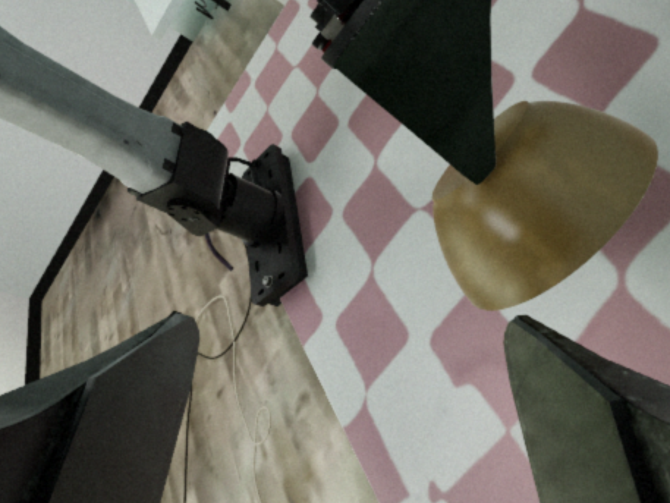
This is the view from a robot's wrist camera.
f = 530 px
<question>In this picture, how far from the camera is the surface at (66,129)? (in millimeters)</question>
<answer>436 mm</answer>
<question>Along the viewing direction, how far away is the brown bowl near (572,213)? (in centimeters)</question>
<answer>21.8 cm</answer>
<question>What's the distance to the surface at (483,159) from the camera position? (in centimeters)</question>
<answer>22.9 cm</answer>
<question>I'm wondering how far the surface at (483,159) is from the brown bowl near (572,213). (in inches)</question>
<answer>1.7 in</answer>
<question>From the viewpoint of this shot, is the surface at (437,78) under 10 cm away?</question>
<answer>no</answer>
